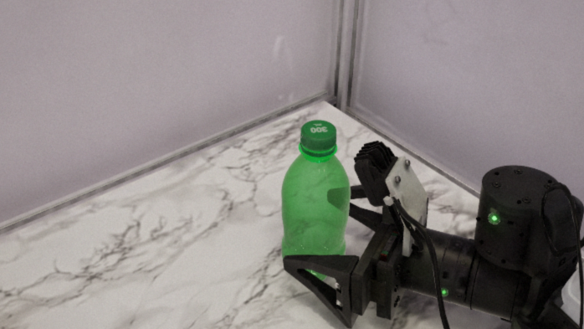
Question: For this image, determine the depth of the spot at pixel (522, 208).
Answer: 43.5 centimetres from the camera.

Question: I'd like the distance from the camera to the green bottle cap at (322, 140).
Answer: Close to 49.7 centimetres.

Question: In this picture, how far from the camera is the spot at pixel (530, 238)?
Answer: I'd say 44.5 centimetres.

Question: Need the farther of the spot at pixel (433, 222) and the spot at pixel (389, 140) from the camera.
Answer: It's the spot at pixel (389, 140).

